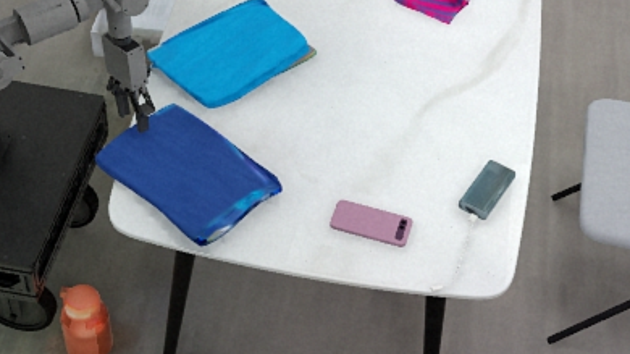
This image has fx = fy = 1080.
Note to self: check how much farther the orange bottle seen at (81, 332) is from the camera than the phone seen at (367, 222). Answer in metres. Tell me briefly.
Just about 0.45 metres.

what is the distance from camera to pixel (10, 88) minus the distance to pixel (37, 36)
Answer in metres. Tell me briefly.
Around 0.84 metres deeper.

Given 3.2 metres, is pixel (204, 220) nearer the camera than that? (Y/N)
Y.

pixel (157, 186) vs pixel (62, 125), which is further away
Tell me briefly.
That's pixel (62, 125).

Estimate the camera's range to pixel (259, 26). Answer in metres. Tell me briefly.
Estimated at 2.51 metres.

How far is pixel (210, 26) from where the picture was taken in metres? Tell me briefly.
Roughly 2.51 metres.

